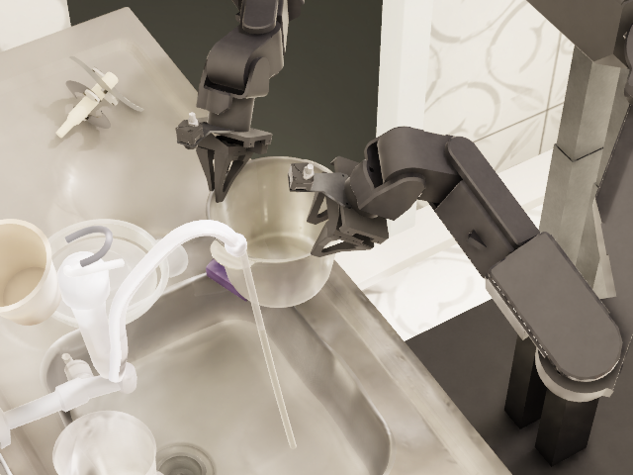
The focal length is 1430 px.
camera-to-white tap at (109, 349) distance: 165 cm.
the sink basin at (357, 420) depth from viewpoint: 191 cm.
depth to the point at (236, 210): 195 cm.
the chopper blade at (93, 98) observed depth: 218 cm.
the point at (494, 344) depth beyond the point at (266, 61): 92 cm.
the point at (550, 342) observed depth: 155 cm.
